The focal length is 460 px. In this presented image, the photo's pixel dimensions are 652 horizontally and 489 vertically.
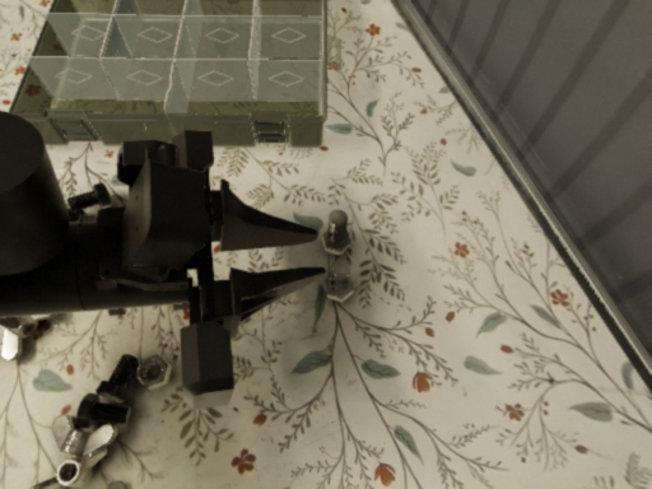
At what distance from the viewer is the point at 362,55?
539 mm

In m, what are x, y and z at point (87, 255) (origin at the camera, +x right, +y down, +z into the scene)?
(-0.140, 0.006, 0.271)

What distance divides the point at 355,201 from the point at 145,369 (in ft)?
0.781

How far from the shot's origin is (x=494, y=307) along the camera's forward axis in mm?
404

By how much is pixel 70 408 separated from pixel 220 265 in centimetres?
16.2

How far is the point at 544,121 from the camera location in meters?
0.449

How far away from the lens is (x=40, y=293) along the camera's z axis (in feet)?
0.872

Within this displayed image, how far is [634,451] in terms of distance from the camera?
353mm

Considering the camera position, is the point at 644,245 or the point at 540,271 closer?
the point at 644,245

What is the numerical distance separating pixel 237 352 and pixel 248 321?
2.7 cm

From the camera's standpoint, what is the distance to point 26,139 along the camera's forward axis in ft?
0.709

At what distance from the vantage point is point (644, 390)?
0.373 m

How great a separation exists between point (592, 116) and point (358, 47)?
10.67 inches

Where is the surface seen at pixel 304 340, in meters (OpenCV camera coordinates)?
(-0.018, 0.081, 0.389)

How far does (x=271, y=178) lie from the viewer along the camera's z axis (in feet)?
1.515

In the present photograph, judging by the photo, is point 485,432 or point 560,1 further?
point 560,1

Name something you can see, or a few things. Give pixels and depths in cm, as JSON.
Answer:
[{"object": "silver wing nut", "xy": [64, 429], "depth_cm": 34.9}, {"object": "black screw", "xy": [121, 413], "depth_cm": 35.0}, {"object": "silver screw", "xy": [336, 232], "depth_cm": 39.5}]

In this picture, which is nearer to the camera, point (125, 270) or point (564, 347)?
point (125, 270)
